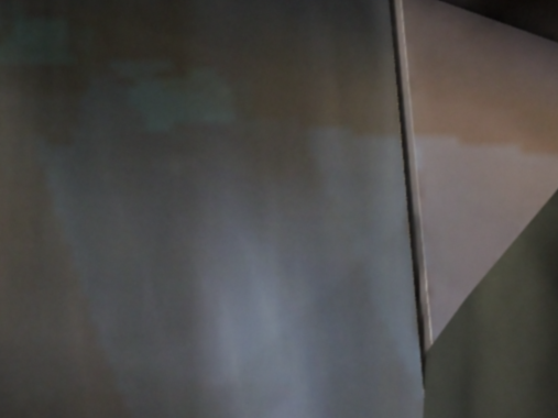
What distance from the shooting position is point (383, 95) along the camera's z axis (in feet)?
0.67

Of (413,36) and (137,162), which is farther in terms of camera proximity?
(413,36)

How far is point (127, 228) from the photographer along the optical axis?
145 mm

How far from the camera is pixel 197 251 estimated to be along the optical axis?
155 millimetres

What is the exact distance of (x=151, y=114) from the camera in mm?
153

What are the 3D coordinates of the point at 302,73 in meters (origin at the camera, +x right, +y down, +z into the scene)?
(0.008, -0.045, 0.186)

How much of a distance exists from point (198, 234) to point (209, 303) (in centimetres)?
1.9

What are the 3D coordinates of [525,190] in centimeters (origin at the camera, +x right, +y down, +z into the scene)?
(10.5, -0.8, 23.9)

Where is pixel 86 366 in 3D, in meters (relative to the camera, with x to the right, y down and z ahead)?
(-0.046, 0.038, 0.134)

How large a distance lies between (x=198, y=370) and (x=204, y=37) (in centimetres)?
9.6

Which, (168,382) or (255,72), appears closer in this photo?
(168,382)

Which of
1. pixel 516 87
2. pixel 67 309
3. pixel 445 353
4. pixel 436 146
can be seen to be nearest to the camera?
pixel 445 353

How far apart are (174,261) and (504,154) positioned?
0.15 m

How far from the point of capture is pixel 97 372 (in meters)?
0.14

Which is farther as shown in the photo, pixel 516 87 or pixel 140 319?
pixel 516 87

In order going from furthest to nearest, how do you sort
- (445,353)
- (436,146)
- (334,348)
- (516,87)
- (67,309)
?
1. (516,87)
2. (436,146)
3. (334,348)
4. (67,309)
5. (445,353)

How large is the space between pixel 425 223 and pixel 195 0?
0.11 m

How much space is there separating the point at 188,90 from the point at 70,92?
0.110 feet

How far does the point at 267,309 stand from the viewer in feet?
0.54

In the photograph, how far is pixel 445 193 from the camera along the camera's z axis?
211 mm

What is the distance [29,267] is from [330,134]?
10.3 centimetres

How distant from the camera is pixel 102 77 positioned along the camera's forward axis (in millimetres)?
147

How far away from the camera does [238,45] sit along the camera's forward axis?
0.17m
